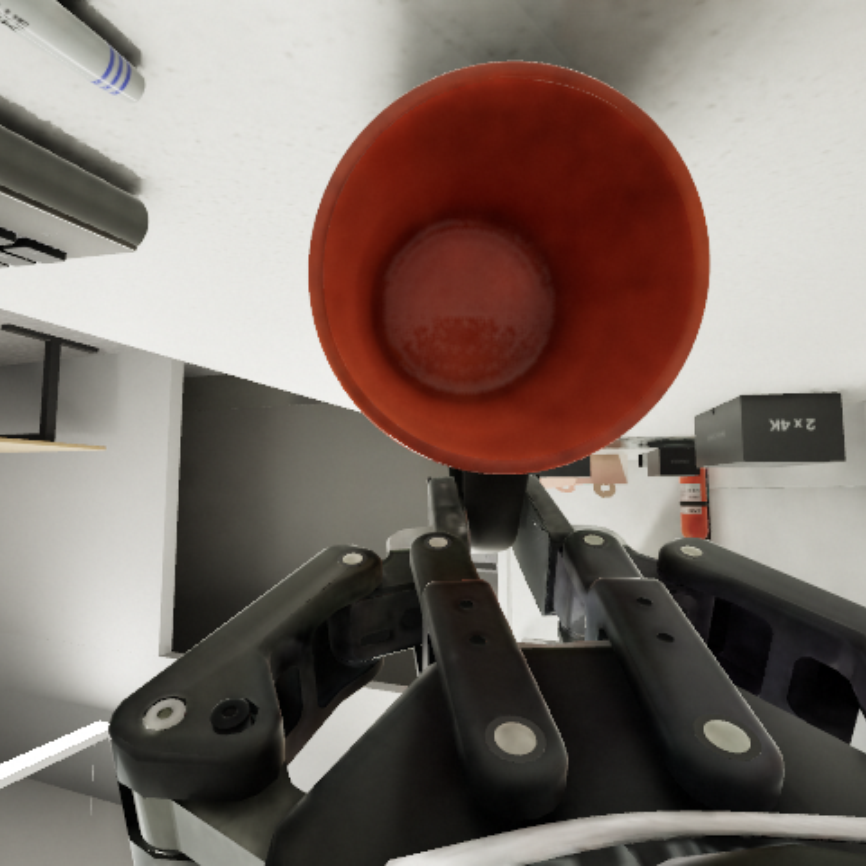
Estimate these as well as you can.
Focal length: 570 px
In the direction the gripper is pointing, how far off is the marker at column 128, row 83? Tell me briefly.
0.6 cm more.

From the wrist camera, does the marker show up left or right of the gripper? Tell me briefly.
My answer: left.

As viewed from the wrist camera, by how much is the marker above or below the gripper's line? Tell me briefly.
Should be 11.3 cm up.

